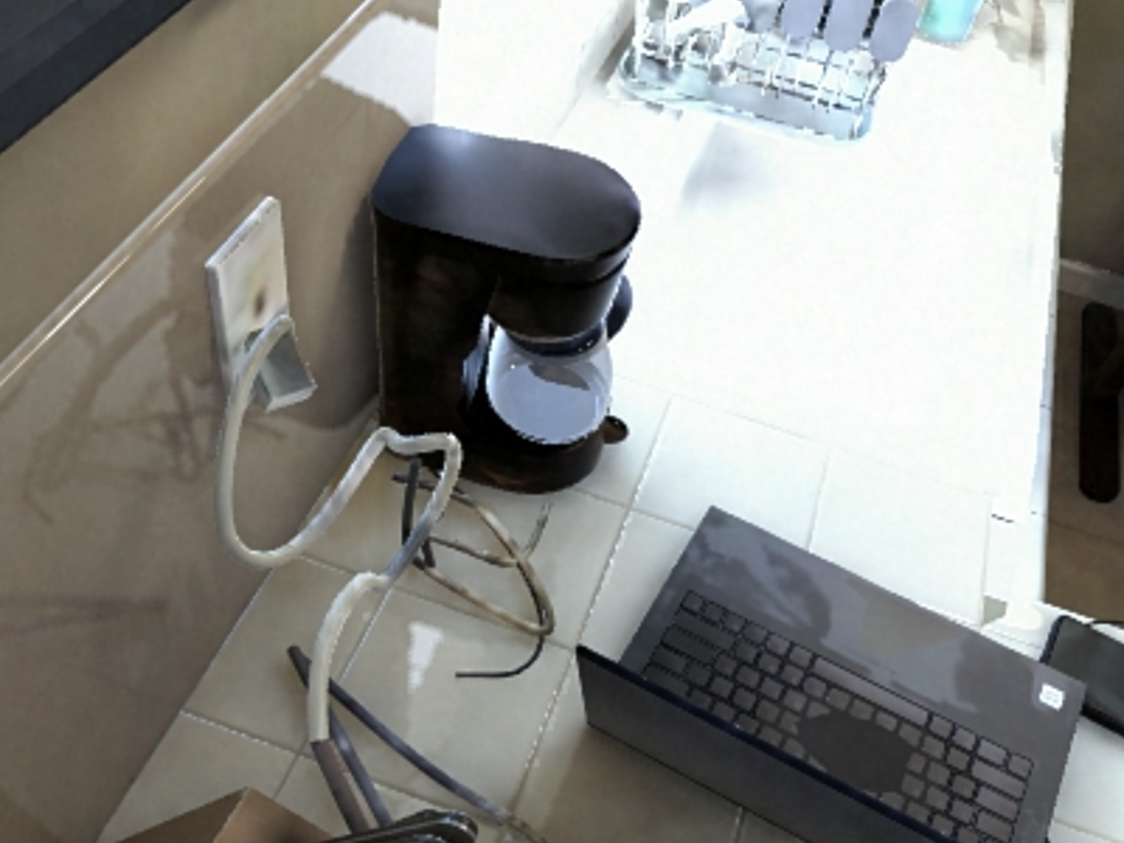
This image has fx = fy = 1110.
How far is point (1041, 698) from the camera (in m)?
0.85
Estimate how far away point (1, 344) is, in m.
0.47
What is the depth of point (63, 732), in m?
0.62
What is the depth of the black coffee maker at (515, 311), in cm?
81.8
